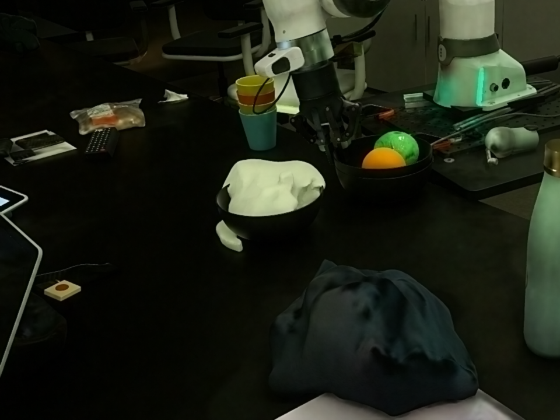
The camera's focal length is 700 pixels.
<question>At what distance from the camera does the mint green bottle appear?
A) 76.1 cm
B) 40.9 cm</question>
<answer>A)</answer>
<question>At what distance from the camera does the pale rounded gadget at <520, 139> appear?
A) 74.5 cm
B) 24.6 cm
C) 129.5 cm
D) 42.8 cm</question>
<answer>C)</answer>
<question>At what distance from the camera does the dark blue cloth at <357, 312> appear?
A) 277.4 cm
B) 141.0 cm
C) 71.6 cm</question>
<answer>C)</answer>
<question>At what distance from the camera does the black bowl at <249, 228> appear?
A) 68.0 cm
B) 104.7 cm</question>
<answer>B)</answer>
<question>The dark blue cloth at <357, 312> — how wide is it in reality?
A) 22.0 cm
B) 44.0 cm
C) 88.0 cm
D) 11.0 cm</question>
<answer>A)</answer>
